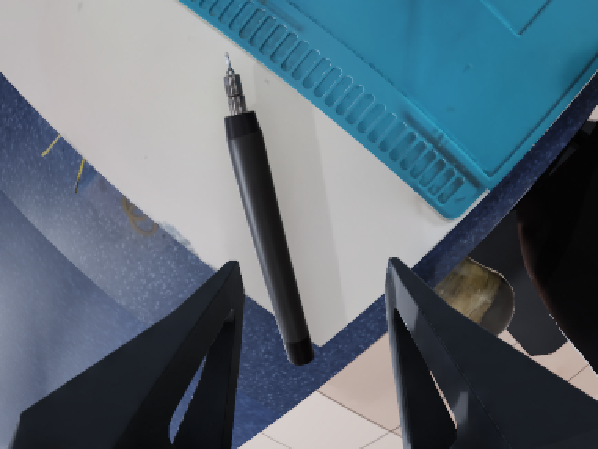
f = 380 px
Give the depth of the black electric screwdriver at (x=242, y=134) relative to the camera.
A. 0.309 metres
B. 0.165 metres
B
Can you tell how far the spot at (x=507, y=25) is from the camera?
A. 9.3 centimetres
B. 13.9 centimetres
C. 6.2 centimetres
B
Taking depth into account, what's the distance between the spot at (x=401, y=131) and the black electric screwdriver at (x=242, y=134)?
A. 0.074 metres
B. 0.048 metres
A
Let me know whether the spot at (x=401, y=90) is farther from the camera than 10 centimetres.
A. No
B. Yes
B
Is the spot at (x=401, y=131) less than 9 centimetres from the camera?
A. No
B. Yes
A
